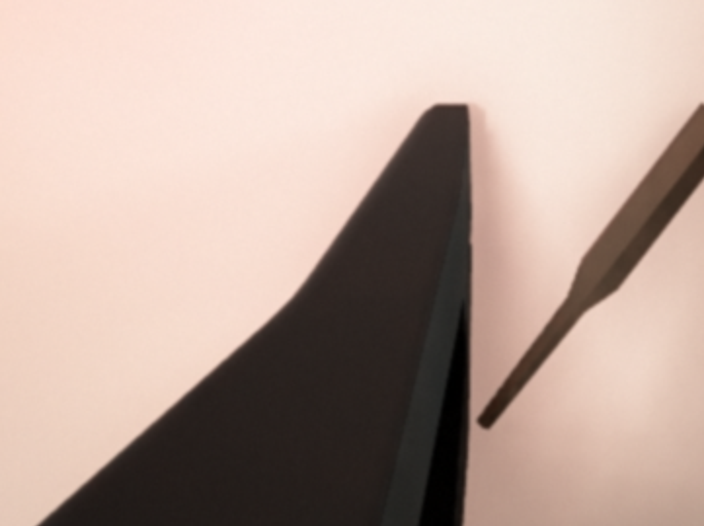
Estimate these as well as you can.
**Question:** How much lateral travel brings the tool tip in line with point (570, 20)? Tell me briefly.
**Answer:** 5 millimetres left, roughly.

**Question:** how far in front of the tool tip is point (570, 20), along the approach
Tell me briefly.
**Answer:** About 7 millimetres along the axis.

